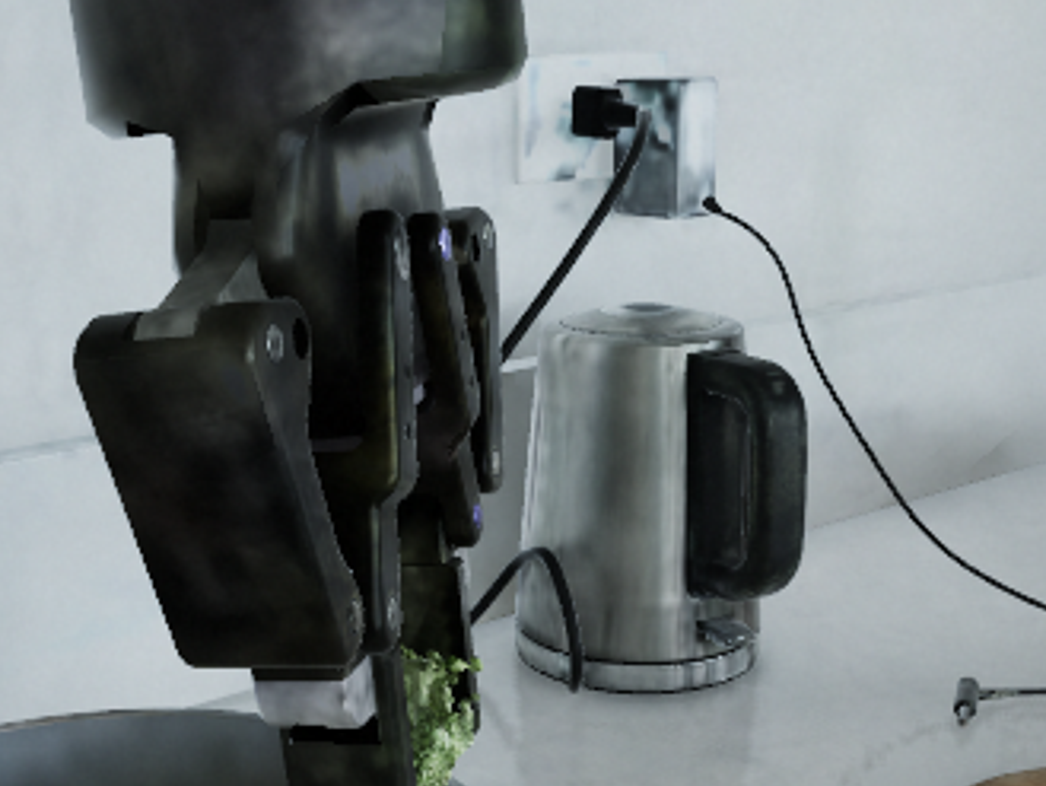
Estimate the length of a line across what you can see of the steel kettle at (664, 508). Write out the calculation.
True size ≈ 18.9 cm
Endpoints: (664, 305), (664, 665)
Apparent size = 665 − 305 = 360 px
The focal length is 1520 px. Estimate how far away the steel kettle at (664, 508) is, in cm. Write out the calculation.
Distance from the camera = focal length × true size ÷ apparent size = 1520 × 18.9 ÷ 360 = 79.8 cm
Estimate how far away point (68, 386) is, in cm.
76.3
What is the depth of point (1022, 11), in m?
1.111
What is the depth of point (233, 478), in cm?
21.1
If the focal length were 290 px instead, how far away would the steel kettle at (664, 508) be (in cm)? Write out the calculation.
Distance from the camera = focal length × true size ÷ apparent size = 290 × 18.9 ÷ 360 = 15.2 cm
